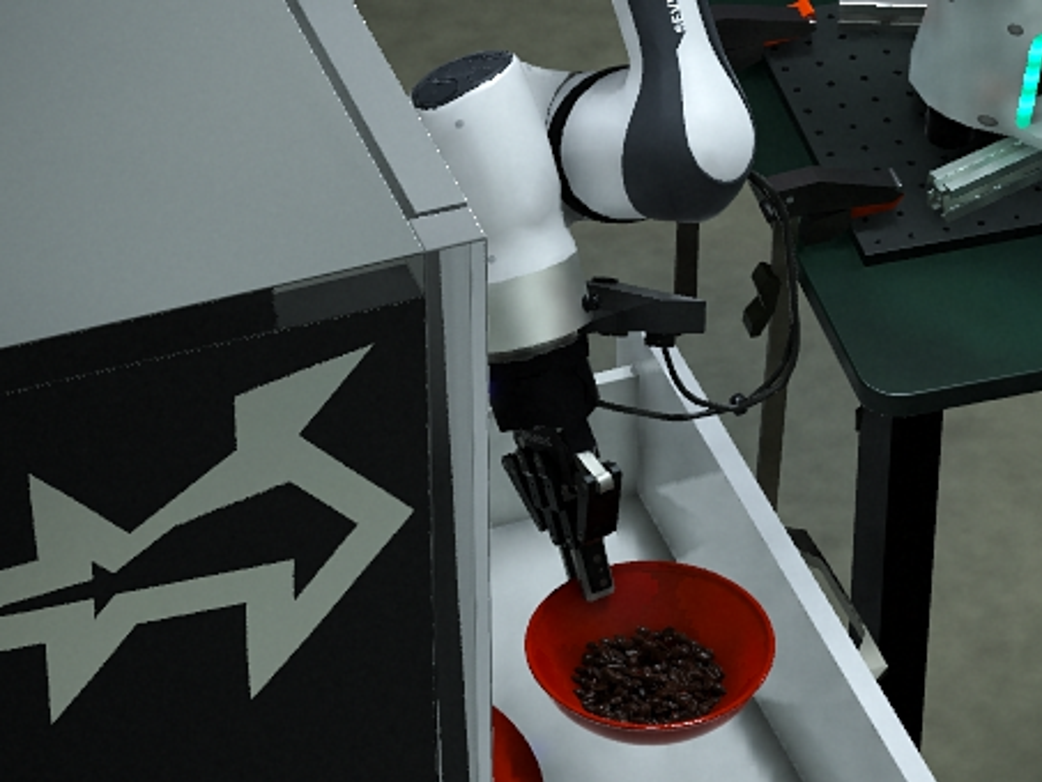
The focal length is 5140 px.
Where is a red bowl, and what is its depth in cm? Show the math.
Position in the image: (629, 642)
Opposite edges: (524, 653), (775, 653)
Size in the image = 775 − 524 = 251 px
Real size ≈ 15.9 cm
Distance = focal length × real size ÷ size in the image = 5140 × 15.9 ÷ 251 = 325.6 cm
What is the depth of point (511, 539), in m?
3.755
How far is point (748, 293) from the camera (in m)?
5.103
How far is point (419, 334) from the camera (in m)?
1.710
